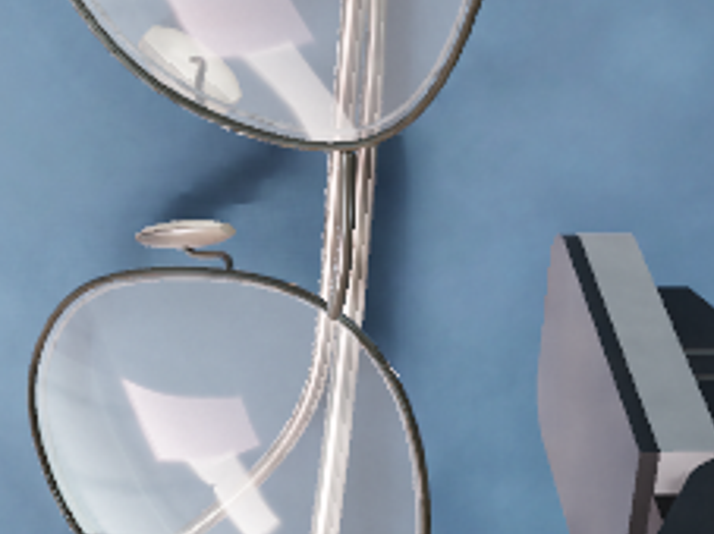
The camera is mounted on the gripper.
Q1. Could you tell me how far apart the spot at (33,136) and the spot at (671,45) really are? I need it in centimeters. Just the number.
A1. 7.0

Q2. Find the distance between the spot at (4,321) and the spot at (630,183). I need it in centimeters. Just the number.
A2. 7.3

Q3. What's the distance from my viewpoint to the spot at (4,20)? I need it in centimeters. Just the number.
A3. 20.0

